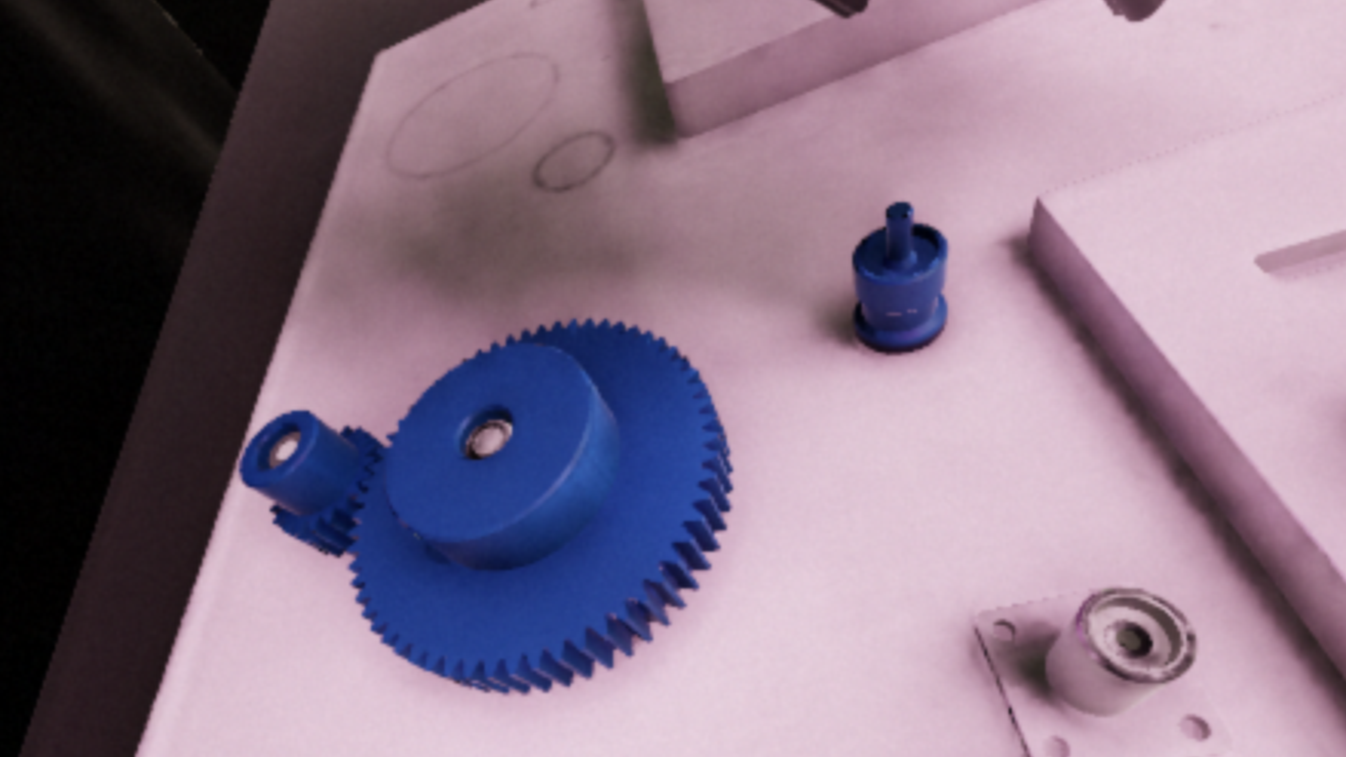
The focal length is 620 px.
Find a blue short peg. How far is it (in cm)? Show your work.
Position in the image: (887, 292)
Edges: (899, 202), (899, 354)
Apparent span = 354 − 202 = 152 px
True span ≈ 2.2 cm
Depth = focal length × true span ÷ apparent span = 620 × 2.2 ÷ 152 = 9.0 cm
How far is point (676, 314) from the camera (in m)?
0.12
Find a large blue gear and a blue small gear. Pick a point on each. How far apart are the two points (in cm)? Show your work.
Large blue gear: pixel (550, 605), depth ≈ 8.1 cm
Blue small gear: pixel (295, 491), depth ≈ 10.0 cm
Offset across the image ≈ 4.6 cm
Depth offset = 10.0 − 8.1 = 1.9 cm
Distance = √(offset across the image² + depth offset²) = √(4.6² + 1.9²) = 5.0 cm
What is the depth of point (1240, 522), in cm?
6.8
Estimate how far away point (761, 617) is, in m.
0.08
